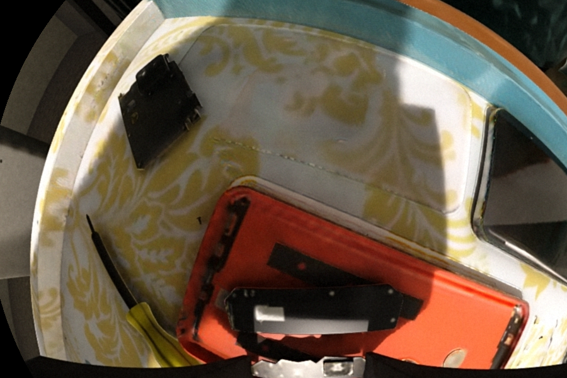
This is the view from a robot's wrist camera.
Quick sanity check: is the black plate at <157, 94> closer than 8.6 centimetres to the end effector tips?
nope

